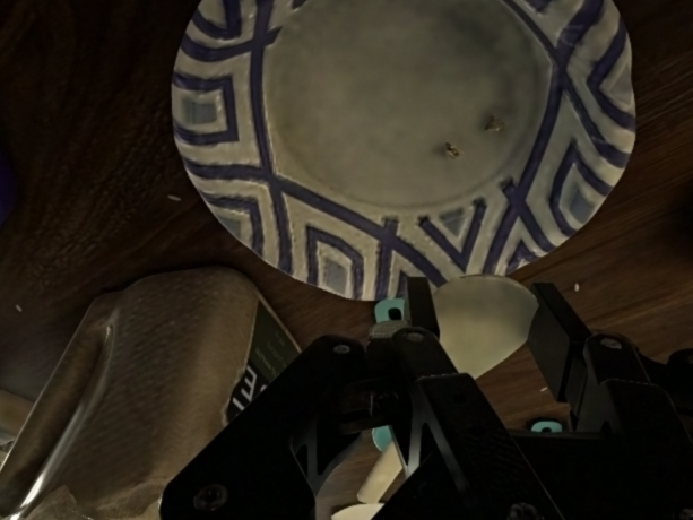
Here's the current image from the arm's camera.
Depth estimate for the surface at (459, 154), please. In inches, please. 8.1 inches.
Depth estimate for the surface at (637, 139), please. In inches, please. 7.6 inches.
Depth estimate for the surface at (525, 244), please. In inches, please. 7.7 inches.
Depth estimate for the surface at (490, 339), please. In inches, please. 6.9 inches.
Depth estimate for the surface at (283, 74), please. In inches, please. 7.3 inches.
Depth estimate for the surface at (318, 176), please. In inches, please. 8.6 inches.
